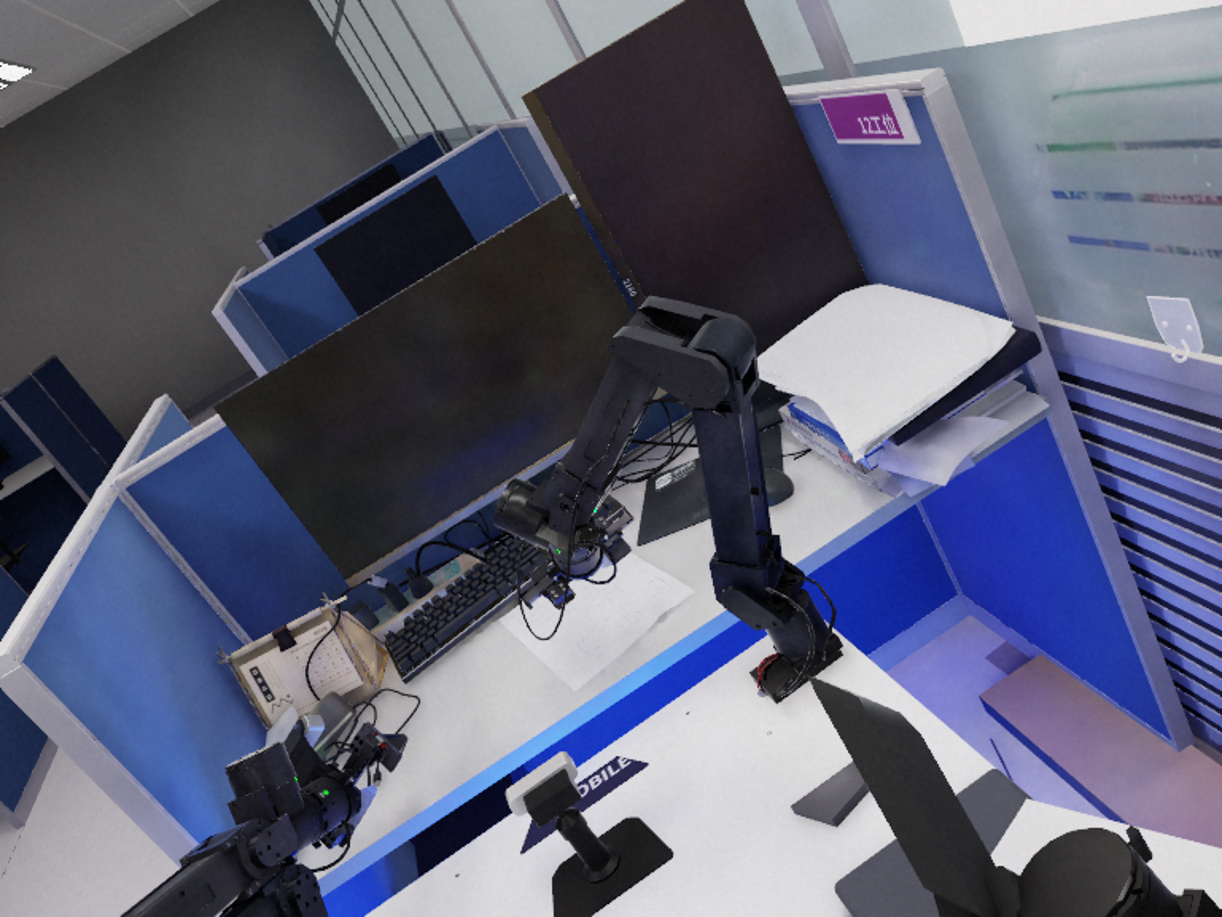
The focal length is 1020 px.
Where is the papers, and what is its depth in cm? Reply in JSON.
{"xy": [871, 382], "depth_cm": 135.5}
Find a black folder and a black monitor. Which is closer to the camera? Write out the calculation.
Black folder: at (988, 373), depth ≈ 126.3 cm
Black monitor: at (525, 325), depth ≈ 157.9 cm
Depths: 126.3 < 157.9
Closer: black folder
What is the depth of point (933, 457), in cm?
127.9
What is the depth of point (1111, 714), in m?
1.739
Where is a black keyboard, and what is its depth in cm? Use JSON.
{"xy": [420, 631], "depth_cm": 161.3}
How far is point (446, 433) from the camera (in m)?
1.603
